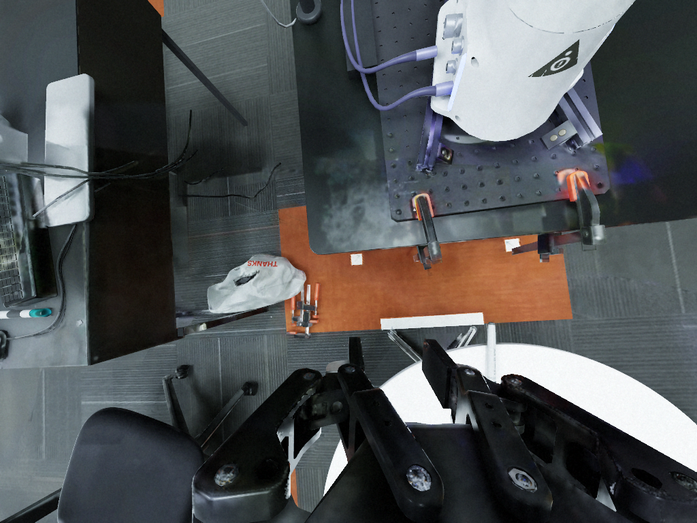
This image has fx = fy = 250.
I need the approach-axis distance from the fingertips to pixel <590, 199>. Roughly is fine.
18 centimeters
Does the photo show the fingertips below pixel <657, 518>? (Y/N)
N
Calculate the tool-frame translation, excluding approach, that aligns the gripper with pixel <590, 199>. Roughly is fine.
29 centimeters right and 12 centimeters up
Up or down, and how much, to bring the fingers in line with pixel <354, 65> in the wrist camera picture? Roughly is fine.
34 centimeters up
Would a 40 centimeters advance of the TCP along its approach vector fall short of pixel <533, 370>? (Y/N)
N
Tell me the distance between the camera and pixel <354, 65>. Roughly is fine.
41 centimeters
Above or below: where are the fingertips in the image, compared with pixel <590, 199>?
below
